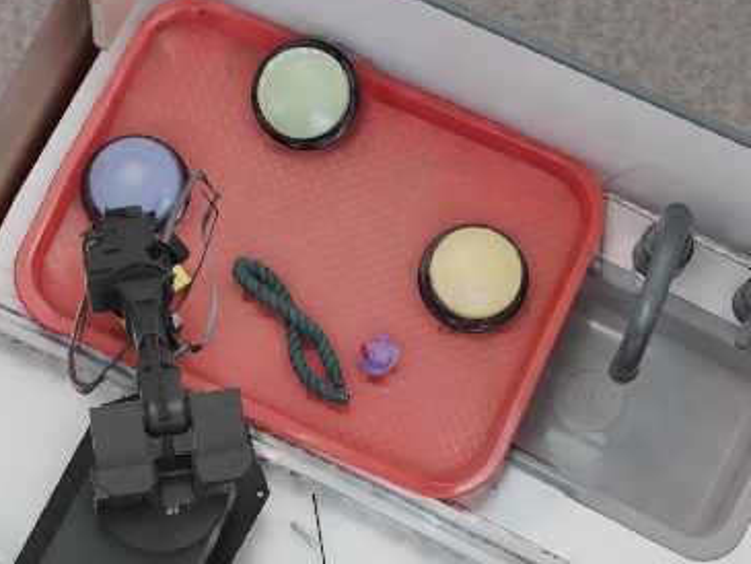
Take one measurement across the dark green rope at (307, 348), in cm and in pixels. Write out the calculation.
Physical span ≈ 13.5 cm
Endpoints: (251, 259), (341, 403)
Span in pixels = sqrt((341 - 251)^2 + (403 - 259)^2) = 170 px
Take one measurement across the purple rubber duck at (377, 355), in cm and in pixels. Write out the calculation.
Physical span ≈ 3.2 cm
Endpoints: (360, 355), (399, 355)
Span in pixels = 399 - 360 = 39 px
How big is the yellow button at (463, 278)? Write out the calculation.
Physical span ≈ 8.7 cm
Endpoints: (417, 278), (528, 278)
Span in pixels = 528 - 417 = 111 px
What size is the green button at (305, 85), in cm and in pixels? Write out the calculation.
Physical span ≈ 8.9 cm
Endpoints: (305, 39), (305, 150)
Span in pixels = 150 - 39 = 111 px
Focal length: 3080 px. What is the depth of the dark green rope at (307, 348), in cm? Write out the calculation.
Depth = focal length * physical span / span in pixels = 3080 * 13.5 / 170 = 244.6 cm
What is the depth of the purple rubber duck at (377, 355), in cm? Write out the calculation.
Depth = focal length * physical span / span in pixels = 3080 * 3.2 / 39 = 252.7 cm
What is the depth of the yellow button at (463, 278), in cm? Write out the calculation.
Depth = focal length * physical span / span in pixels = 3080 * 8.7 / 111 = 241.4 cm
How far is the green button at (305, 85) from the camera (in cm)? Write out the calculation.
Depth = focal length * physical span / span in pixels = 3080 * 8.9 / 111 = 247.0 cm
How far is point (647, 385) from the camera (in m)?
2.498
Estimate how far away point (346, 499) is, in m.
2.405
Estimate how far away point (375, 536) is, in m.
2.419
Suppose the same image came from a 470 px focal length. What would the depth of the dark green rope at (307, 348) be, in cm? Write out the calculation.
Depth = focal length * physical span / span in pixels = 470 * 13.5 / 170 = 37.3 cm
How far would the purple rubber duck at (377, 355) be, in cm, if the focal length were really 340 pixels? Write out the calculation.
Depth = focal length * physical span / span in pixels = 340 * 3.2 / 39 = 27.9 cm
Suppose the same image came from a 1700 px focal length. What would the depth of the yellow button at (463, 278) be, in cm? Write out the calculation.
Depth = focal length * physical span / span in pixels = 1700 * 8.7 / 111 = 133.2 cm
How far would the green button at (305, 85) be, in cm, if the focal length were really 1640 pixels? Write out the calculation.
Depth = focal length * physical span / span in pixels = 1640 * 8.9 / 111 = 131.5 cm
